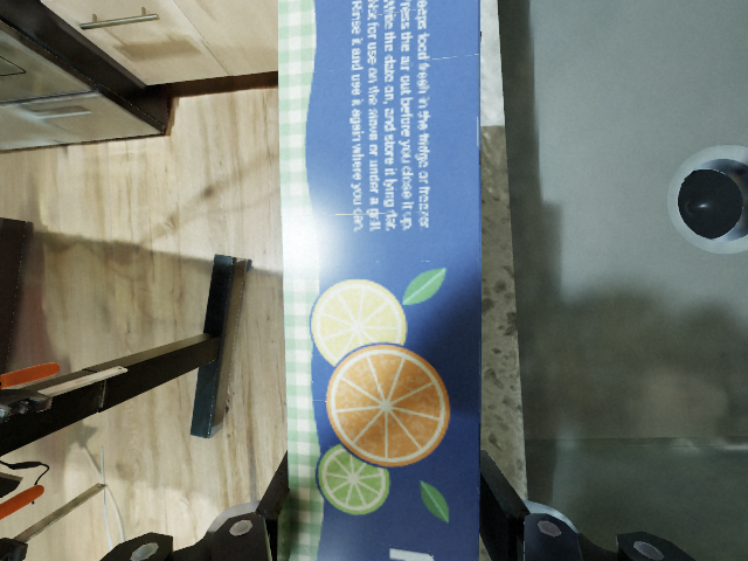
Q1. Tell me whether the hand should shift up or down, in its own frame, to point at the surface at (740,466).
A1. Down.

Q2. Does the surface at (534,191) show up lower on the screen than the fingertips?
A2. Nope.

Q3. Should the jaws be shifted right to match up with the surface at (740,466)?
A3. Yep.

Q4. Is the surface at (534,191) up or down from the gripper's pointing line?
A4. Up.

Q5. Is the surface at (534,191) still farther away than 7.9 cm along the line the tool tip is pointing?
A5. Yep.

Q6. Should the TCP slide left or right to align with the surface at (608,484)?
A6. Right.

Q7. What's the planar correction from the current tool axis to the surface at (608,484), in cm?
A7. Right 19.9 cm, down 9.6 cm.

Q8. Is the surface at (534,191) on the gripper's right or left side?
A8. Right.

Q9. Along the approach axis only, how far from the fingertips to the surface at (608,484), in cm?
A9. 14.4 cm.

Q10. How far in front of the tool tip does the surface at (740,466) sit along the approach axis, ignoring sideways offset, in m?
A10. 0.156 m.

